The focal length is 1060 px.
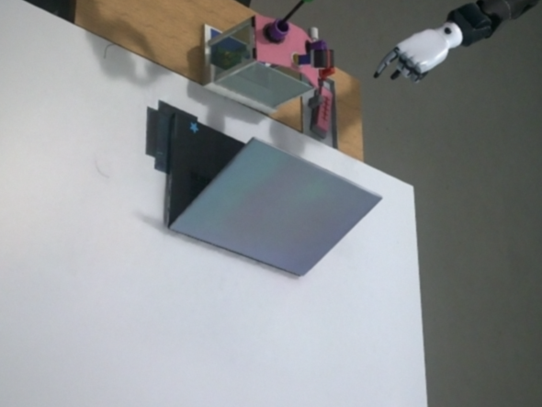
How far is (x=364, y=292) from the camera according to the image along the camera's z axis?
2.41 meters

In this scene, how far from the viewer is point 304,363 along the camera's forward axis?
2.20 meters

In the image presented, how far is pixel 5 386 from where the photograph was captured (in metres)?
1.67

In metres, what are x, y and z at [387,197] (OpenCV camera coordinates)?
(0.282, -0.013, 2.584)

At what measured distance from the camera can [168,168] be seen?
2.06m

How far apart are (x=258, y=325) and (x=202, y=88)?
0.50 metres

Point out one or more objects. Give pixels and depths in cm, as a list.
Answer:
- house-shaped box (254,83): 220.5 cm
- laptop (263,177): 198.9 cm
- hollow tube (284,28): 213.4 cm

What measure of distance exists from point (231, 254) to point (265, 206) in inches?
5.60

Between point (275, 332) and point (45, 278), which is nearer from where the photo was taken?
point (45, 278)

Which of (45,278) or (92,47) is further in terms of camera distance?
(92,47)

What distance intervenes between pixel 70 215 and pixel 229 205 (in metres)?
0.31

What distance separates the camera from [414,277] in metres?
2.57

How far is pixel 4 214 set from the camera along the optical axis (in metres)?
1.75

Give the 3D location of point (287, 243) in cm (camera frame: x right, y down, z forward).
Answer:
(3.4, 8.2, 215.3)

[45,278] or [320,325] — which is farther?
[320,325]

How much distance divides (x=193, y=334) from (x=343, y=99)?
868mm

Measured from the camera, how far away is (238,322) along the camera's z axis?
2.09 metres

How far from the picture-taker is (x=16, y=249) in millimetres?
1754
